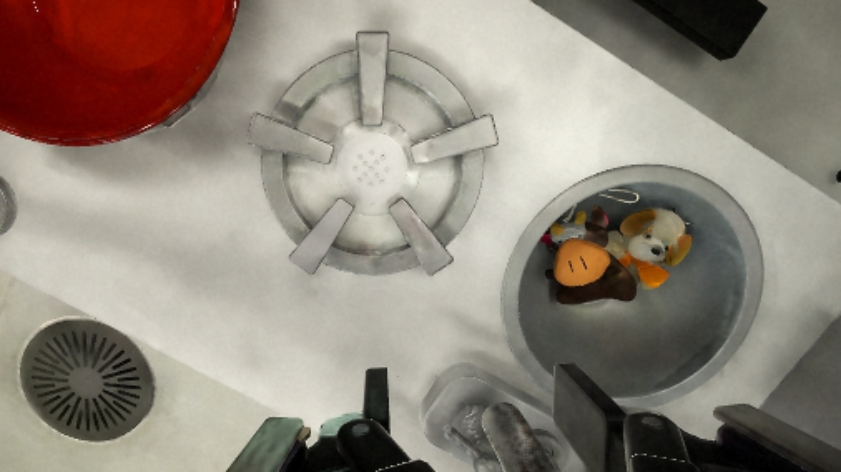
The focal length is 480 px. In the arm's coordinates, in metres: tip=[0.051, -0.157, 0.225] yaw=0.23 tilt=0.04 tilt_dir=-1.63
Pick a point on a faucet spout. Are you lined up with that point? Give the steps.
Faucet spout: pixel (517, 462)
Spot straight below the gripper: (427, 276)
Offset right in the picture: about 0.023 m
Offset up in the picture: about -0.043 m
Picture right, in the arm's axes = (cos(yaw), sin(yaw)) = (cos(0.23), sin(0.23)) = (0.974, 0.228)
Picture up, in the arm's axes = (-sin(yaw), cos(yaw)) = (-0.228, 0.974)
Move = offset right * picture right + offset up * picture up = 0.023 * (0.974, 0.228) + (-0.043) * (-0.228, 0.974) = (0.032, -0.037) m
Target = tip + move = (0.051, -0.157) + (0.032, -0.037) = (0.083, -0.194) m
Distance to move = sqrt(0.032^2 + (-0.037)^2) = 0.049 m
Lined up (within 0.02 m)? 0.049 >= 0.02, so no
